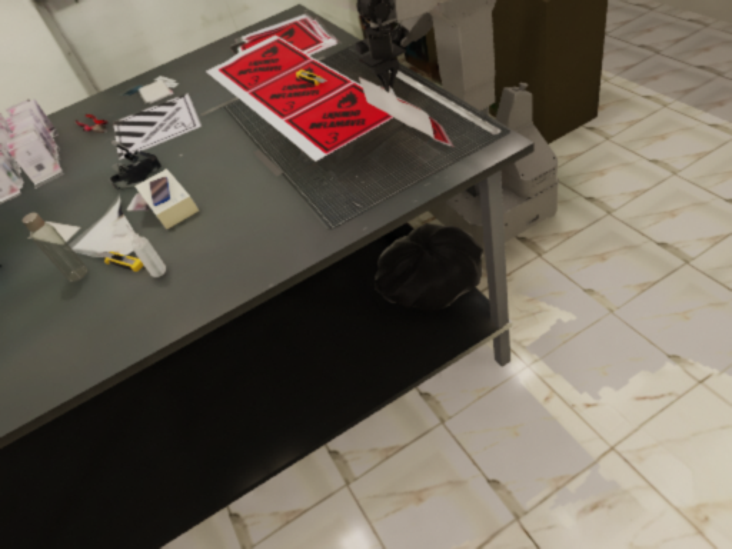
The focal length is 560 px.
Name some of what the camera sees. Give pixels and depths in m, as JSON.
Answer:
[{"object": "hazard label sheet", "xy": [409, 119], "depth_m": 1.500}, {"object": "red hazard sign strip", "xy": [269, 72], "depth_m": 2.191}, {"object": "dark grey cutting mat", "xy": [346, 179], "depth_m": 1.612}, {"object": "white paper sheet", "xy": [95, 243], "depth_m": 1.657}, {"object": "black bag", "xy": [421, 272], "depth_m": 2.134}]

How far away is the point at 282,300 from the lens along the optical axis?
2.472 meters

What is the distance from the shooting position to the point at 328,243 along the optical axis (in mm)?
1444

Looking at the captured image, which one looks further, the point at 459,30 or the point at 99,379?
the point at 459,30

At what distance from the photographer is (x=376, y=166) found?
5.324 feet

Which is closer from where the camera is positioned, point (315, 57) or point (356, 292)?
point (315, 57)

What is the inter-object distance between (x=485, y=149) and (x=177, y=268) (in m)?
0.903

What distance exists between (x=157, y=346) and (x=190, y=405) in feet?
3.121

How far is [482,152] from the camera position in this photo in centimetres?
156.5

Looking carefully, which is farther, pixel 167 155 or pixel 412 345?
pixel 412 345

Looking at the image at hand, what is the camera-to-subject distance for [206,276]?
145.9 centimetres

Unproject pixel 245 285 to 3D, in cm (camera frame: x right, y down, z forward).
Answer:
(-30.2, 2.7, 140.5)

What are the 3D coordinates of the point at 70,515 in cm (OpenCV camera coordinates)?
(-104.0, 84.8, 198.0)

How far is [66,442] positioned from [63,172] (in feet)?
3.426

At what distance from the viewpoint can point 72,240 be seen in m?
1.703

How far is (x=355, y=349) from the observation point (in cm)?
220.6

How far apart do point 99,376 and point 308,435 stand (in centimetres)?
87.2

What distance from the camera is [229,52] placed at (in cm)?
242.0
